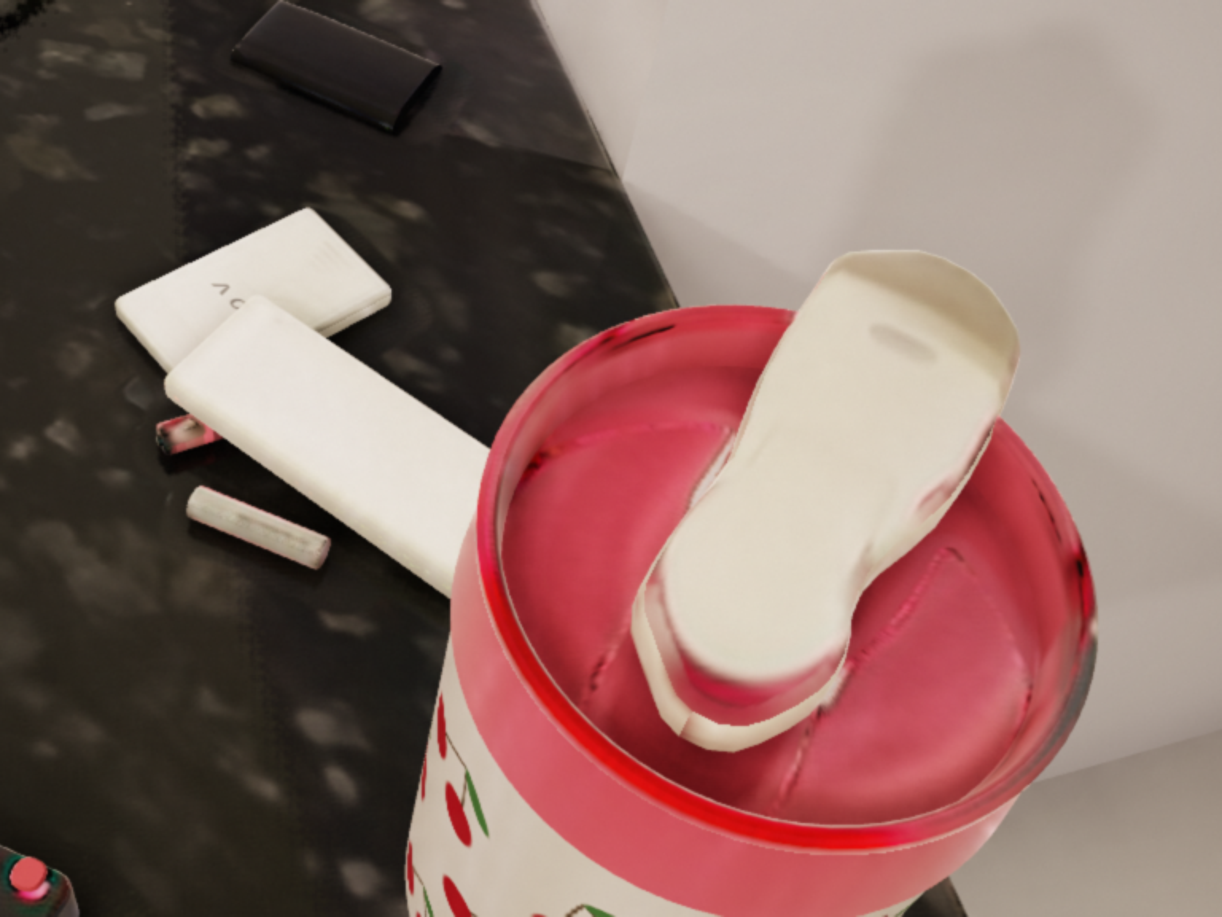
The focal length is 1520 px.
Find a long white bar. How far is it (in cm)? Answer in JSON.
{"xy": [284, 381], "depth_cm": 46.9}
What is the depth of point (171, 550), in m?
0.45
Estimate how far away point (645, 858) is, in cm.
19.7
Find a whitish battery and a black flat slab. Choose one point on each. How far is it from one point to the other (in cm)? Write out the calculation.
Whitish battery: at (282, 537), depth ≈ 44.9 cm
Black flat slab: at (287, 48), depth ≈ 57.8 cm
Gap in the image plane ≈ 18.0 cm
Depth gap = 57.8 − 44.9 = 12.9 cm
Distance = √(gap in the image plane² + depth gap²) = √(18.0² + 12.9²) = 22.1 cm
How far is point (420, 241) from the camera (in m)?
0.54
